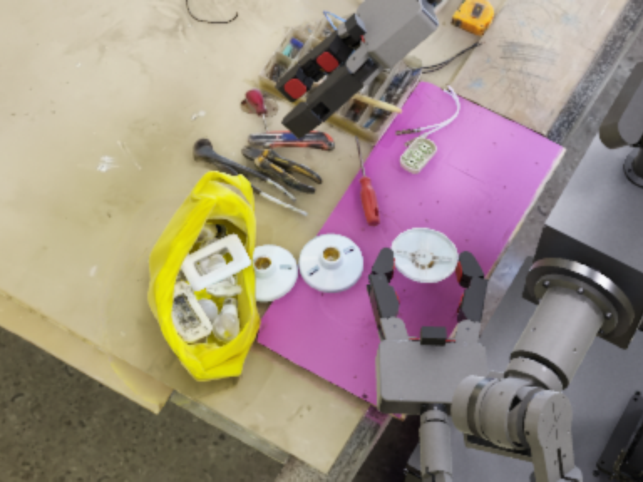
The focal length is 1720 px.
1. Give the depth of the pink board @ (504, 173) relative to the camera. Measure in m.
~3.14 metres
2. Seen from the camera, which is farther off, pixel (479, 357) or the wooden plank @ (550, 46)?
The wooden plank @ (550, 46)
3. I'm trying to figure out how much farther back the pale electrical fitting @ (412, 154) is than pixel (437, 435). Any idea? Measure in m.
~0.44 metres
